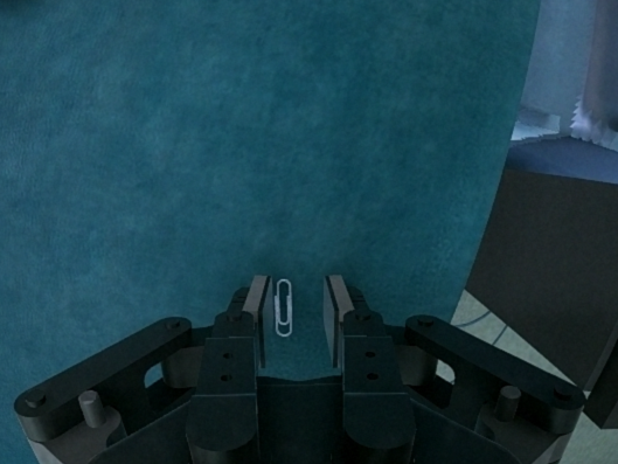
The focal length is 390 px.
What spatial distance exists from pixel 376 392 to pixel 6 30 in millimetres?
226

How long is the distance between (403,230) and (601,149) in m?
0.298

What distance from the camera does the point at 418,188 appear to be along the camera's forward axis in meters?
0.164

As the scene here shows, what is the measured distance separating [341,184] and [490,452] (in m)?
0.122

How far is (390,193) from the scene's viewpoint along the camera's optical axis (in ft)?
0.537

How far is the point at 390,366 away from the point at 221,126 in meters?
0.118

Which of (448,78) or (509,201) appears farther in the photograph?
(509,201)

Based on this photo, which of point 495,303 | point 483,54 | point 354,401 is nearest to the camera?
point 354,401

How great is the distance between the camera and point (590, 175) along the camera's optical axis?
443 mm

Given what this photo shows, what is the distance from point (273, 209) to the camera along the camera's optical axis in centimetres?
16.3

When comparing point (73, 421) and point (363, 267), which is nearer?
point (73, 421)

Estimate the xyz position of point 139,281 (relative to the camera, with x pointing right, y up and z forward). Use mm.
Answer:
(-78, -23, 167)

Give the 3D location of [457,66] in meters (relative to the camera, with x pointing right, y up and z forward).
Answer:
(0.066, 0.074, 0.153)

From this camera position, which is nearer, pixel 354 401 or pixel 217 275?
pixel 354 401

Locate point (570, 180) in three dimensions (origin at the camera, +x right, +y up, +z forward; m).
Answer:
(0.216, 0.042, 0.268)

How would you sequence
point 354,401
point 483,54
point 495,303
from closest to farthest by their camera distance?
point 354,401 → point 483,54 → point 495,303

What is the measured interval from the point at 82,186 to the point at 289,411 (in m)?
0.142

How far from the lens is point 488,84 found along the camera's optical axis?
15.5 centimetres

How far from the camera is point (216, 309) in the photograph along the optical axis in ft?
0.561

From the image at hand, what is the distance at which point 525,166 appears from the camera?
512 millimetres

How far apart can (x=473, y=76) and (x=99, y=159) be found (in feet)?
0.565

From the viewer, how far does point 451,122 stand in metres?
0.158

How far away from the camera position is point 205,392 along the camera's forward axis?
2.77 inches
